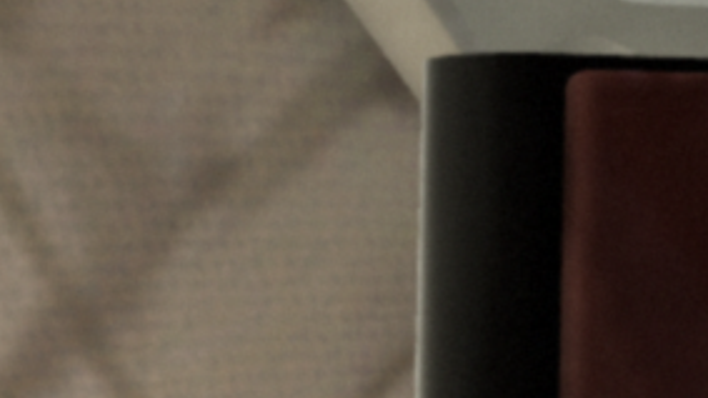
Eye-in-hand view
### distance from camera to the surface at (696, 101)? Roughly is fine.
Seen from the camera, the surface at (696, 101) lies at a depth of 4 inches.

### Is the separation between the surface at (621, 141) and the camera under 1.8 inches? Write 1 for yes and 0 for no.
0

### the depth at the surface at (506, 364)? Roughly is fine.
The surface at (506, 364) appears at a camera distance of 4 inches.

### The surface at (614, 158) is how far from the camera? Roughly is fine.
The estimated depth of the surface at (614, 158) from the camera is 4 inches.

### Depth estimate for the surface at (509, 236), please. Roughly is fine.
As far as I can tell, the surface at (509, 236) is 4 inches from the camera.

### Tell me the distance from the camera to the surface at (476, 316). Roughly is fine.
The z-distance from the camera to the surface at (476, 316) is 4 inches.

